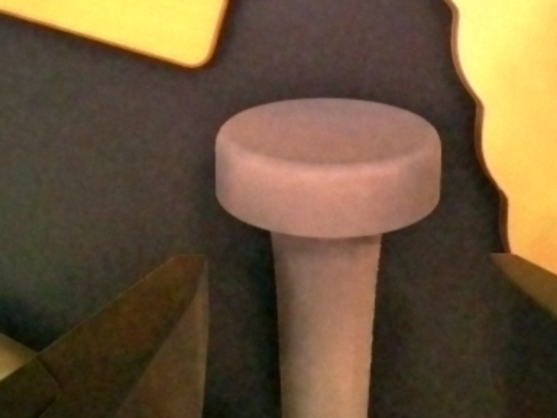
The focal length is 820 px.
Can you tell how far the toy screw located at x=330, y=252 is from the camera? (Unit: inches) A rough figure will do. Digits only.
5
